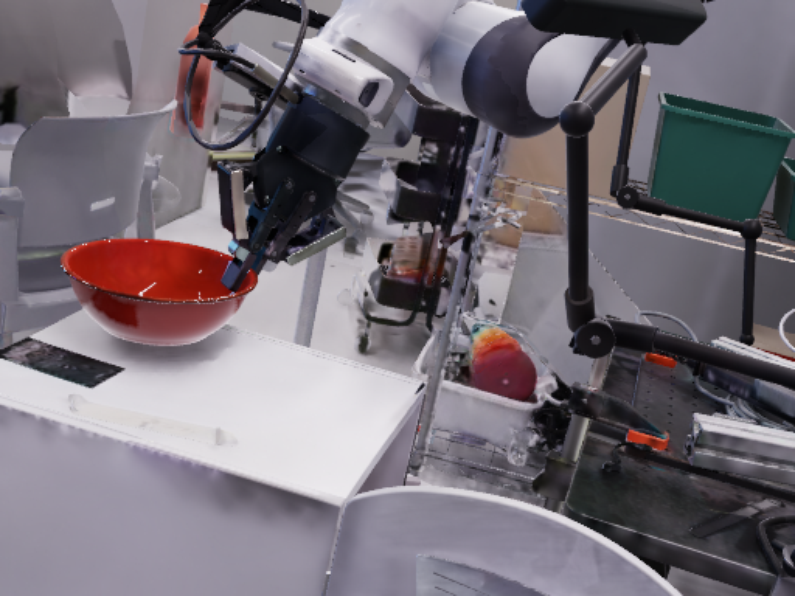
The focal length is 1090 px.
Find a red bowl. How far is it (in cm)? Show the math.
Pixel: (177, 306)
Endpoints: (74, 292), (249, 292)
Size in the image = 249 - 74 = 175 px
True size: about 13.6 cm
Distance from the camera = focal length * true size / size in the image = 1090 * 13.6 / 175 = 84.7 cm
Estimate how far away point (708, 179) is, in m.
2.18
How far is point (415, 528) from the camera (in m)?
0.68
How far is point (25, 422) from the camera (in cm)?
74.7
